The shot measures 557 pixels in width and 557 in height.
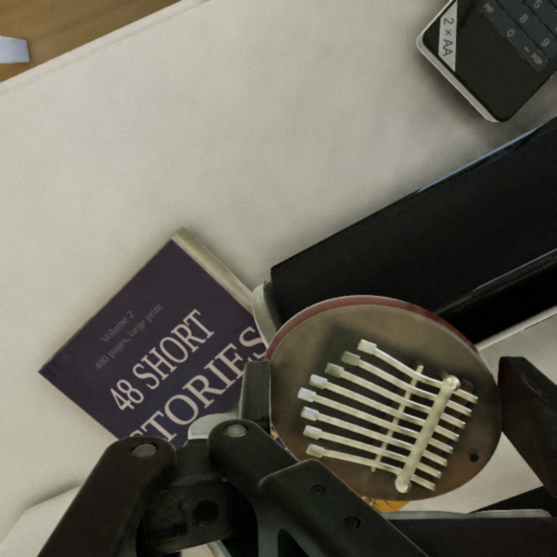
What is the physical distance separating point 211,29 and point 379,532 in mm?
241

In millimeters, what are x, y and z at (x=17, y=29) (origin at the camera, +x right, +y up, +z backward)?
(-393, 376, -841)

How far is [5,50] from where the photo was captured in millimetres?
780

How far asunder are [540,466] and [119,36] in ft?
0.806

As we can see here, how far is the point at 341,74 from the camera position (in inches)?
10.48

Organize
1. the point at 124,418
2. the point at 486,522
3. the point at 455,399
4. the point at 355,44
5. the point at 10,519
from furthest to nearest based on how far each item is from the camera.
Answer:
the point at 10,519 > the point at 124,418 > the point at 355,44 > the point at 455,399 > the point at 486,522

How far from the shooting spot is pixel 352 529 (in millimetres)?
82

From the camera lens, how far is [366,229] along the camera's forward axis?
0.832 feet

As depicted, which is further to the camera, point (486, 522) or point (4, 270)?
point (4, 270)

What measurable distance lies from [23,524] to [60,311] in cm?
12.4

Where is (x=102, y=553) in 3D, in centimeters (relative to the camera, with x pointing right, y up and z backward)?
(-2.6, -4.1, -8.3)

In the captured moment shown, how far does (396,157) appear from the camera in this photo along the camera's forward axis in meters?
0.277

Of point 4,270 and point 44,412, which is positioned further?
point 44,412

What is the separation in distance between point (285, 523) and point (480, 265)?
0.149 meters

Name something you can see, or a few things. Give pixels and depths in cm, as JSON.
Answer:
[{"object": "small kalimba", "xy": [338, 403], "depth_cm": 15.5}]

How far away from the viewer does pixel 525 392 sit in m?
0.145

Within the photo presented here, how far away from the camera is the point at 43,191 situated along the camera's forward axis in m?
0.283

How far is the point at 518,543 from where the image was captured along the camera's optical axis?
8.8 centimetres
